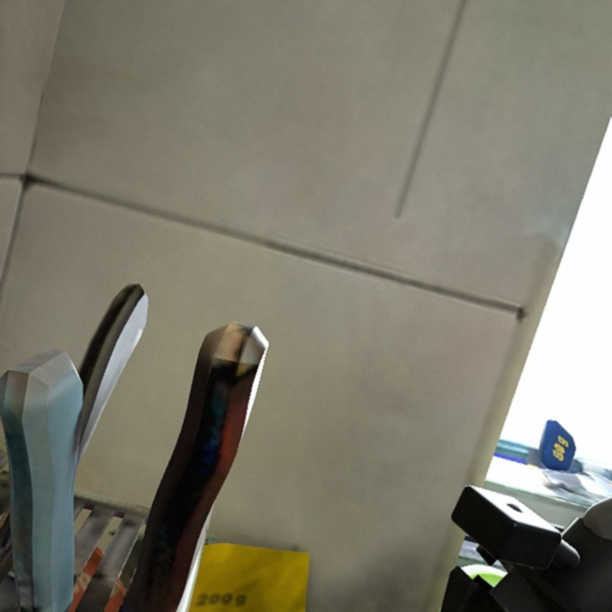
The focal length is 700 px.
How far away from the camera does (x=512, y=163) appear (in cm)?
50.9

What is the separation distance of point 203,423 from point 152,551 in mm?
65

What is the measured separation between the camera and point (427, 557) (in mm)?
559

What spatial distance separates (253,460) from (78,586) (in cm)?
15.4

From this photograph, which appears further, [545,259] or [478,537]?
[545,259]

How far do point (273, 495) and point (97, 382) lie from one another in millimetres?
266

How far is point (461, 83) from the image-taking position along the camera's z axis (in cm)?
49.9

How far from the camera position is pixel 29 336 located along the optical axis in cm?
52.1

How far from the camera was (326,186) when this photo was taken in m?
0.509

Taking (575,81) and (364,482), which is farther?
(364,482)

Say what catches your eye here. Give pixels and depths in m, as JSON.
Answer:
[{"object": "rack", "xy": [101, 514], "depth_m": 0.333}, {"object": "brown handled knife", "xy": [184, 509], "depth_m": 0.223}, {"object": "blue container", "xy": [561, 448], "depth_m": 1.221}, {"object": "blue handled knife", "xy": [40, 565], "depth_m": 0.220}]

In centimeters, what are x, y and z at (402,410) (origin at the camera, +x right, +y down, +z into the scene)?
(7.4, 8.1, 53.9)

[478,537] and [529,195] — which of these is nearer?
[478,537]

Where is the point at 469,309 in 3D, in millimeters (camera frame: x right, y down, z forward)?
(124, 3, 527)

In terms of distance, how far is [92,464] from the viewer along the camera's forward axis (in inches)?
21.23

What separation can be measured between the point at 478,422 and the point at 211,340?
0.385 meters

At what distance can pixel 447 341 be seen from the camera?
0.530 meters

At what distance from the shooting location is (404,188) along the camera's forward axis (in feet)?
1.675
